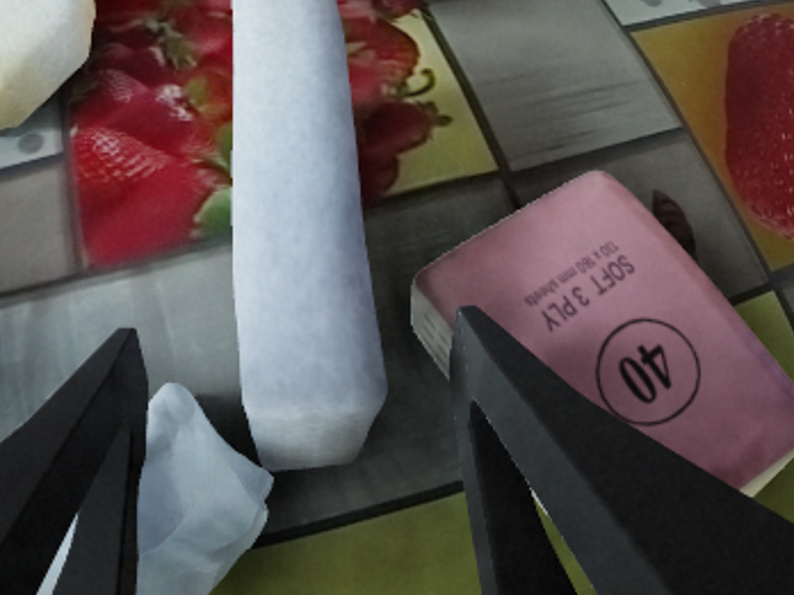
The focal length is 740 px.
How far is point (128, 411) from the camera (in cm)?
10.4
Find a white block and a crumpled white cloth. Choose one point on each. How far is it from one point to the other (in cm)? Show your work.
White block: at (313, 388), depth ≈ 10.1 cm
Crumpled white cloth: at (179, 502), depth ≈ 10.6 cm
Offset in the image plane ≈ 2.8 cm
Depth offset = 10.6 − 10.1 = 0.5 cm
Distance = √(offset in the image plane² + depth offset²) = √(2.8² + 0.5²) = 2.8 cm
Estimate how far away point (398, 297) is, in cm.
16.3
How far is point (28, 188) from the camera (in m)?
0.18
